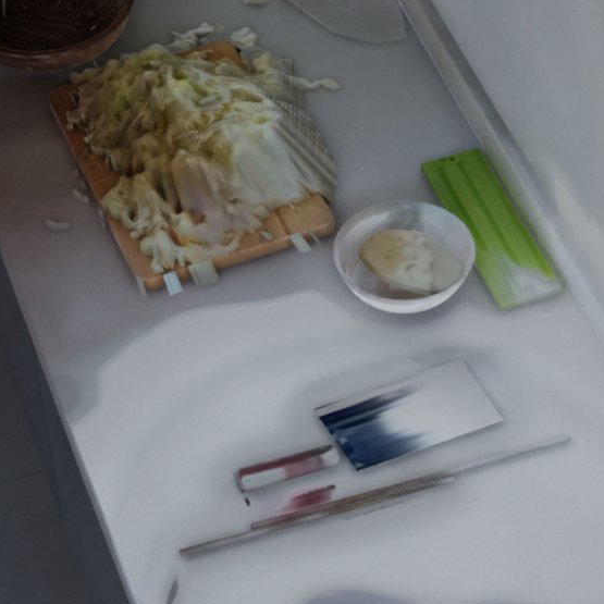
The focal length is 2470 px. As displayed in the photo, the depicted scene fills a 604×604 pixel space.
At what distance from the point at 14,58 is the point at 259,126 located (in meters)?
0.348

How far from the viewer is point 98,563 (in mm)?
3111

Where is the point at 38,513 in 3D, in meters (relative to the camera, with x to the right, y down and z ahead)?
(-0.385, 0.309, 3.612)

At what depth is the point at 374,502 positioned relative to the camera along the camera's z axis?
2593mm

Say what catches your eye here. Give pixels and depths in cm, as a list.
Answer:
- flat rectangular slab (435, 399): 268.7 cm
- long chopstick (444, 481): 260.7 cm
- wooden cutting board (287, 223): 285.9 cm
- flat green slab (468, 196): 288.8 cm
- clear plastic bag (367, 4): 312.8 cm

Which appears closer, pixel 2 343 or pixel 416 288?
pixel 416 288

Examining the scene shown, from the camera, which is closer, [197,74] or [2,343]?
[197,74]

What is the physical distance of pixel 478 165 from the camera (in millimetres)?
2922

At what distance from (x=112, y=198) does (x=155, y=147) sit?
3.06 inches

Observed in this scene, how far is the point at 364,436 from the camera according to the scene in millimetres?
2653

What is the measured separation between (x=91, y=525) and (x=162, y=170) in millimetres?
485

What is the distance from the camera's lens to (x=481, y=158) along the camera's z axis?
293.1 centimetres

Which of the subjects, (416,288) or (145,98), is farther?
(145,98)

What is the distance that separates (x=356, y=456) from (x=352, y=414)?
6.1 centimetres

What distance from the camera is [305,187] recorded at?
2.889m

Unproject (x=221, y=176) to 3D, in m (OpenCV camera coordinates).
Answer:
(-0.093, -0.145, 2.855)

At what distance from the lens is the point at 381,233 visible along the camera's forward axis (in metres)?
2.785

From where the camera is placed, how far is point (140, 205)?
2858 millimetres
